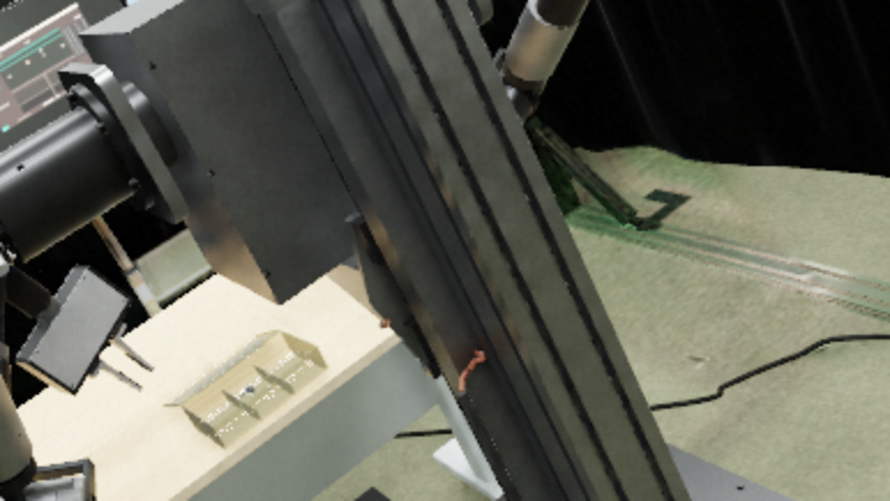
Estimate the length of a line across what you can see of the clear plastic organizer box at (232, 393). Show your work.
Real span ~ 19.1 cm
Endpoints: (193, 424), (302, 339)
Span in the image = sqrt((302 - 193)**2 + (424 - 339)**2) = 138 px
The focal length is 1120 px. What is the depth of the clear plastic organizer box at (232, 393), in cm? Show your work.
Distance from the camera = focal length * real span / span in the image = 1120 * 19.1 / 138 = 155.0 cm
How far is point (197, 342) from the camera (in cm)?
183.7
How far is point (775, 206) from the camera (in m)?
2.595
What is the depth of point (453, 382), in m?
0.979
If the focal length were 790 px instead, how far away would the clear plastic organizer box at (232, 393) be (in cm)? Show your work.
Distance from the camera = focal length * real span / span in the image = 790 * 19.1 / 138 = 109.3 cm
